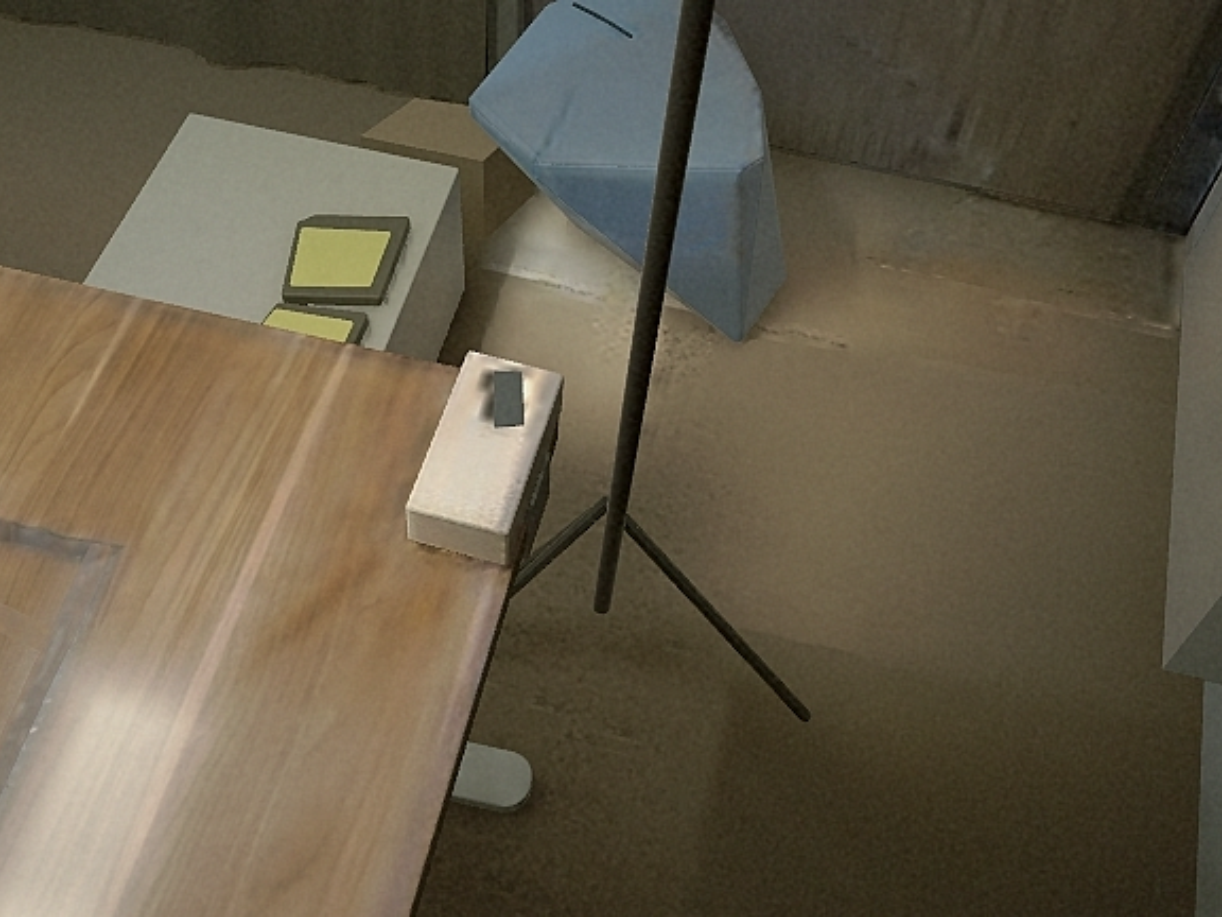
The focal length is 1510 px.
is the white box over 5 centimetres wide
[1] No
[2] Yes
[2] Yes
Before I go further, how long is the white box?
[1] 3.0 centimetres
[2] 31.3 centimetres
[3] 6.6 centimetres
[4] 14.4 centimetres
[4] 14.4 centimetres
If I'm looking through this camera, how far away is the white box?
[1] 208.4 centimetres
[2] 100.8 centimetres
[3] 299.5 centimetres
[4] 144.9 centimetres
[2] 100.8 centimetres
